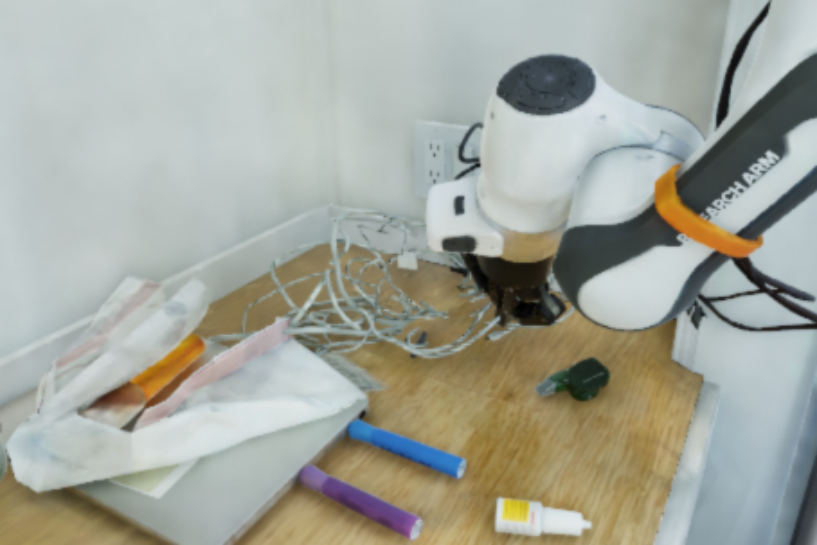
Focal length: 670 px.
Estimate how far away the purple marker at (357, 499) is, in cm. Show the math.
True size ≈ 9.2 cm
Edge pixels: (323, 482), (420, 531)
Size in the image = √((420 - 323)² + (531 - 482)²) = 109 px
Depth = focal length · true size / size in the image = 670 · 9.2 / 109 = 56.6 cm
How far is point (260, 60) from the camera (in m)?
0.89
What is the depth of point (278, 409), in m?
0.63
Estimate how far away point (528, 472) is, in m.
0.61
